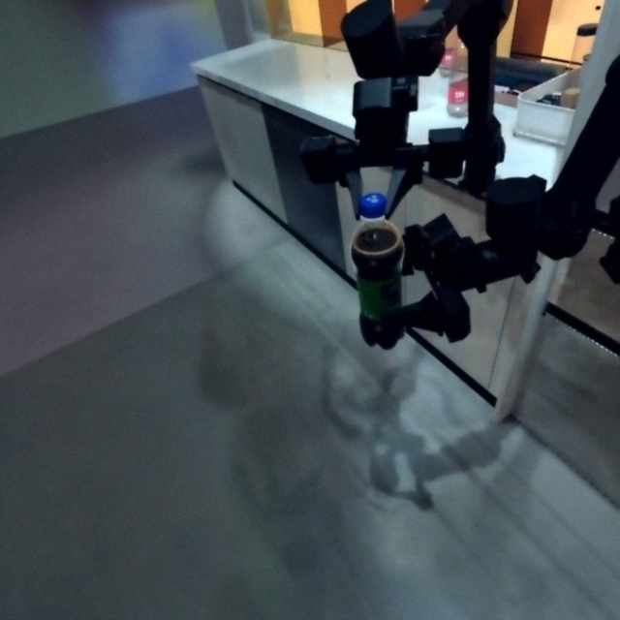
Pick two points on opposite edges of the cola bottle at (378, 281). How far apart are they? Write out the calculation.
Real size ≈ 5.8 cm
Edge pixels: (356, 282), (401, 281)
Size in pixels = √((401 − 356)² + (282 − 281)²) = 45 px
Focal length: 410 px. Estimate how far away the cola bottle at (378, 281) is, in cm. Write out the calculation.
Depth = focal length × real size ÷ size in pixels = 410 × 5.8 ÷ 45 = 52.8 cm
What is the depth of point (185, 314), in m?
2.092
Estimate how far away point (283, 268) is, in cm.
223.8
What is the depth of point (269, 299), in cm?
206.8
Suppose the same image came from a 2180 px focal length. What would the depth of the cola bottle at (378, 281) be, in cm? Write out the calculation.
Depth = focal length × real size ÷ size in pixels = 2180 × 5.8 ÷ 45 = 281.0 cm
